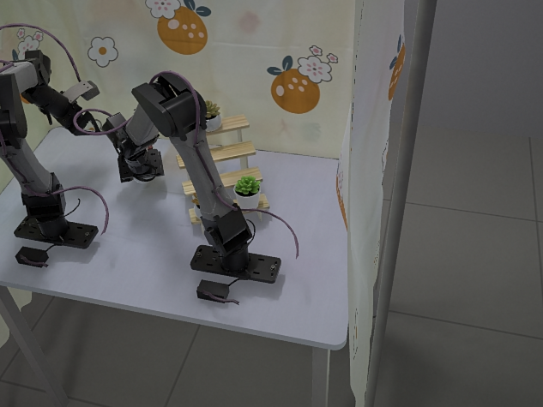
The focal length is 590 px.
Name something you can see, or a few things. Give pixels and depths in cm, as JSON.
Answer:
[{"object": "green succulent", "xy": [251, 191], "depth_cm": 141.7}]

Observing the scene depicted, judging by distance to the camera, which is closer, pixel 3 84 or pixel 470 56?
pixel 3 84

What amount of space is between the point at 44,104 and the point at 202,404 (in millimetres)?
1085

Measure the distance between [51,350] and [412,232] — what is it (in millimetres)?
1479

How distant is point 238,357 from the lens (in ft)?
6.719

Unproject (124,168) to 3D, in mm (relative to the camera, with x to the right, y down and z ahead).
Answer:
(-377, -90, 1504)

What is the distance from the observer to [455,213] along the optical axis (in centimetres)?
252.4

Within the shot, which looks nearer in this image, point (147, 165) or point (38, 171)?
point (38, 171)

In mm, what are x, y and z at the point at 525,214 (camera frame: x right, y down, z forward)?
(1076, 47, 2503)

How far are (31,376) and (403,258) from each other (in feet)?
4.755

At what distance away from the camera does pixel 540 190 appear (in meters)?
2.608

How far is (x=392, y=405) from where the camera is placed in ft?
6.222

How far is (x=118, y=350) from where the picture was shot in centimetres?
209.0

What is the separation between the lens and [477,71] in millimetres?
2730

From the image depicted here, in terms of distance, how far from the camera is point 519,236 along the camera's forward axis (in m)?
2.411

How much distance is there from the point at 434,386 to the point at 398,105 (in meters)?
1.500

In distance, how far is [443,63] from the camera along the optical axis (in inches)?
108.11

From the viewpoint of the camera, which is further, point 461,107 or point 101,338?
point 461,107
